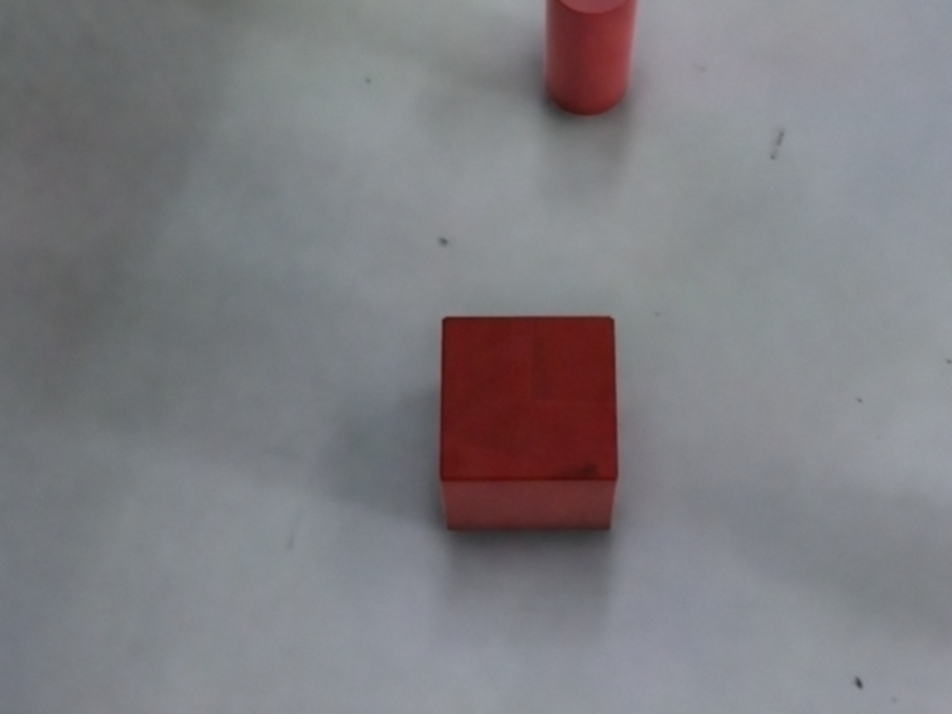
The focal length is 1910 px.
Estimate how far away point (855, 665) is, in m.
0.557
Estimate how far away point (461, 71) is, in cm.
63.4
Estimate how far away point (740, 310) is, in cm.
60.1
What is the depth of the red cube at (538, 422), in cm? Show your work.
Actual size ≈ 4.9 cm
Edges: (440, 424), (617, 422)
Size in the image = √((617 - 440)² + (424 - 422)²) = 177 px
Depth = focal length · actual size / size in the image = 1910 · 4.9 / 177 = 52.9 cm
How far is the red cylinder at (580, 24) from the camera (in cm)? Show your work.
Actual size ≈ 2.8 cm
Edges: (545, 22), (635, 28)
Size in the image = √((635 - 545)² + (28 - 22)²) = 90 px
Depth = focal length · actual size / size in the image = 1910 · 2.8 / 90 = 59.4 cm
